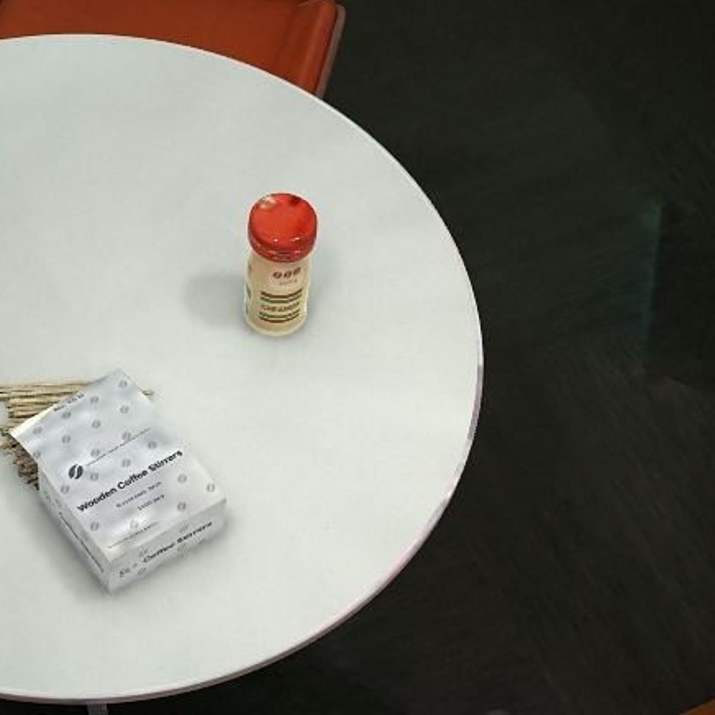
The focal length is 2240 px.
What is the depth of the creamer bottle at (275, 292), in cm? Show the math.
Actual span ≈ 7.1 cm
Opposite edges: (244, 290), (308, 296)
Span in the image = √((308 − 244)² + (296 − 290)²) = 64 px
Distance from the camera = focal length × actual span / span in the image = 2240 × 7.1 / 64 = 248.5 cm
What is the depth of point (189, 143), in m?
2.693
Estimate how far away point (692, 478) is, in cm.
334.8
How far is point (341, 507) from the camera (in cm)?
240.3
